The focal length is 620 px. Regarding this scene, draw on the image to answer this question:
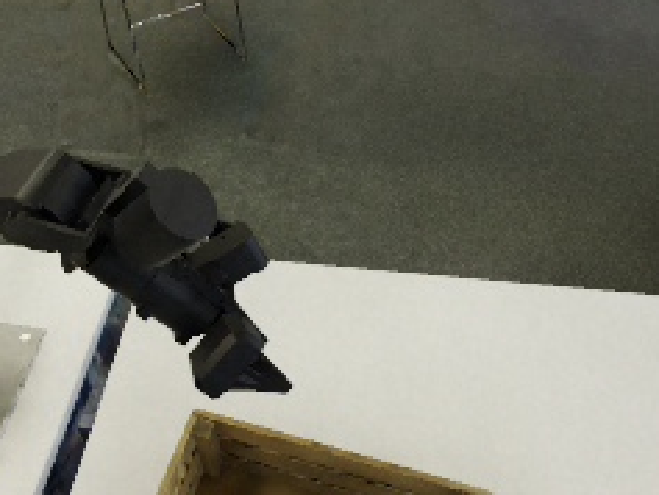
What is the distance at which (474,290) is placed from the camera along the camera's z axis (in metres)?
1.066

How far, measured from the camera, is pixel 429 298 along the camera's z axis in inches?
41.22

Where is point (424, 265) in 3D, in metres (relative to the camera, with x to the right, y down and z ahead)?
(0.288, 0.069, 2.078)

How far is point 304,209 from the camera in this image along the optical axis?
7.273ft

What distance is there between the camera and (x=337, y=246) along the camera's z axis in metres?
2.111

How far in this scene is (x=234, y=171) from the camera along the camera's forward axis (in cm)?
233.3

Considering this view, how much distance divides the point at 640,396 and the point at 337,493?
473 millimetres

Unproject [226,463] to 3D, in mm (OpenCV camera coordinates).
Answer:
(-141, 293, 808)

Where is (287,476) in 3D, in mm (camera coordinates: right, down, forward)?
(-57, 301, 787)

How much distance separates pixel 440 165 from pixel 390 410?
1629mm

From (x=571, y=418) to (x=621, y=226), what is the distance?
1.497 meters

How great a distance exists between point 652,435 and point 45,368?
87.1 cm

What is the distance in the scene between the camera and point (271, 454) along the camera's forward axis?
2.459ft

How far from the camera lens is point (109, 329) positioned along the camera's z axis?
1.002 m

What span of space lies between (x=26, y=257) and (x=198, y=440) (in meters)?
0.522

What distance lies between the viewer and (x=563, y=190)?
2.359m

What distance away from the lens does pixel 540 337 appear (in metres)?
1.011

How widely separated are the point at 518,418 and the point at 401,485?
264 mm
